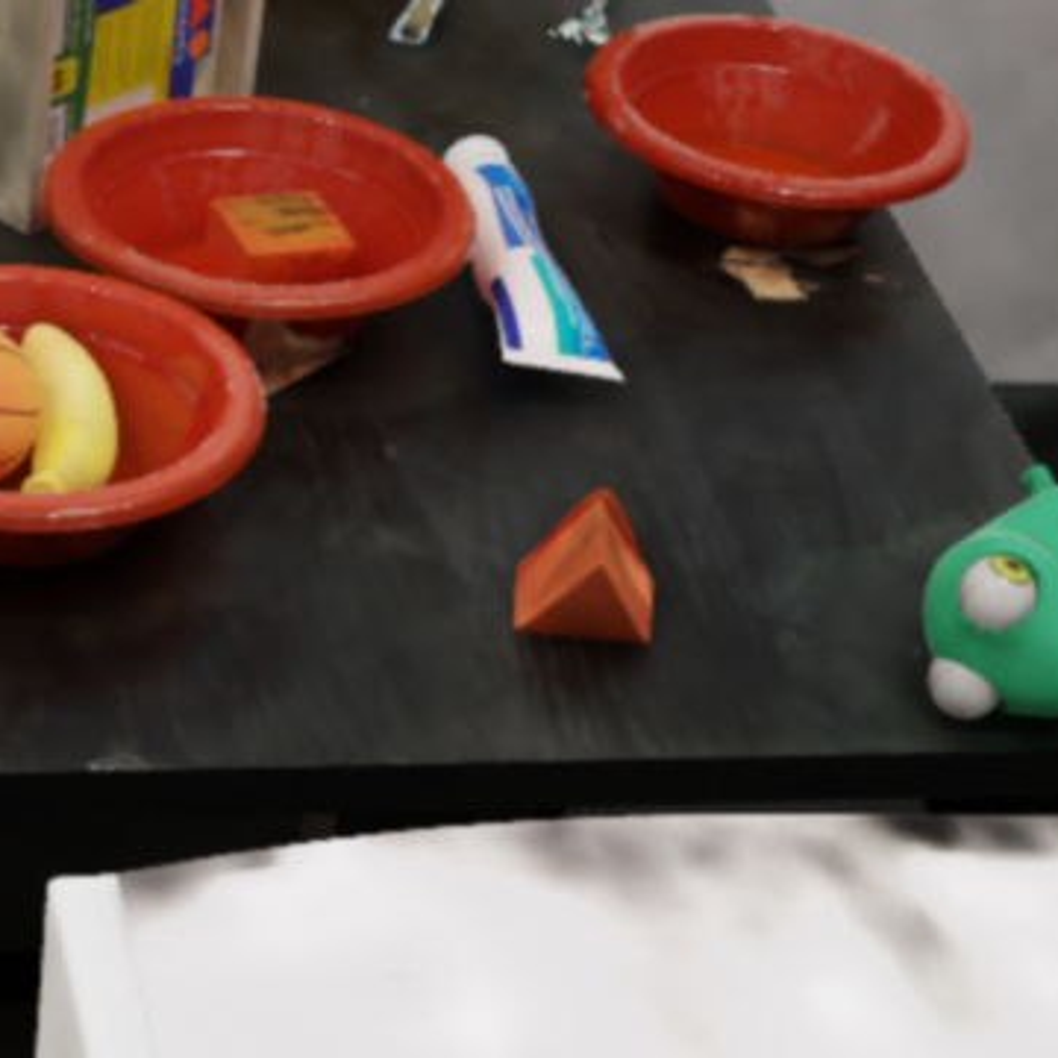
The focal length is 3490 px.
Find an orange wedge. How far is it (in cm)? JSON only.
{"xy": [606, 577], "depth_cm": 126.6}
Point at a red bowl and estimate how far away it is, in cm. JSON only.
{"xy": [780, 130], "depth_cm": 163.9}
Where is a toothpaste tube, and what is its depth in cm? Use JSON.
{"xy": [565, 342], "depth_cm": 141.9}
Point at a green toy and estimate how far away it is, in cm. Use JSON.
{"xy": [1035, 609], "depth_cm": 125.0}
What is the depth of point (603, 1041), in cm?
62.2
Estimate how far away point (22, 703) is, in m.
1.204
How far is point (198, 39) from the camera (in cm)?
153.0
